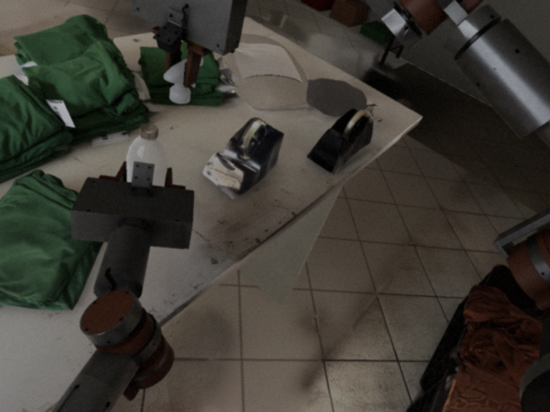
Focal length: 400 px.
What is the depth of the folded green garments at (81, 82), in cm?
76.8
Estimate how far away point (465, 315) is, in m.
1.385
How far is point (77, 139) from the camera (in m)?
0.793
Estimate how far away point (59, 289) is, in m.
0.552
